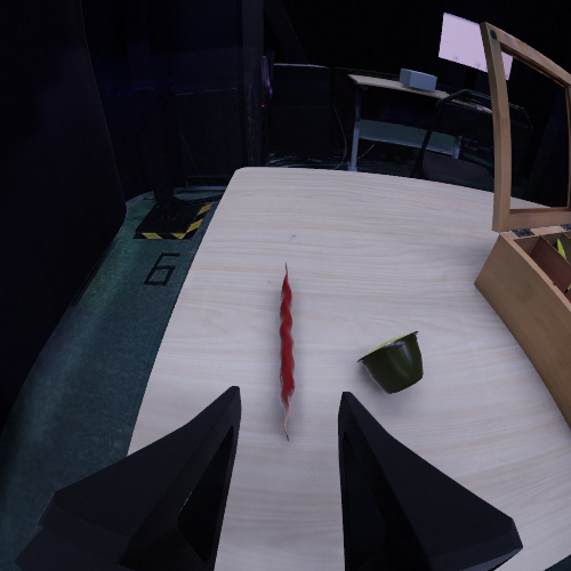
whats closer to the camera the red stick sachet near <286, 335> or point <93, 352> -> the red stick sachet near <286, 335>
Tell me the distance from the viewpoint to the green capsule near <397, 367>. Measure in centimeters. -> approximately 19.2 centimeters
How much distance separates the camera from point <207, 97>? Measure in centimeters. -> approximately 130.4 centimeters
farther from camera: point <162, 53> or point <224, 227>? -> point <162, 53>
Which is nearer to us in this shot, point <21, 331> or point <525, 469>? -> point <525, 469>
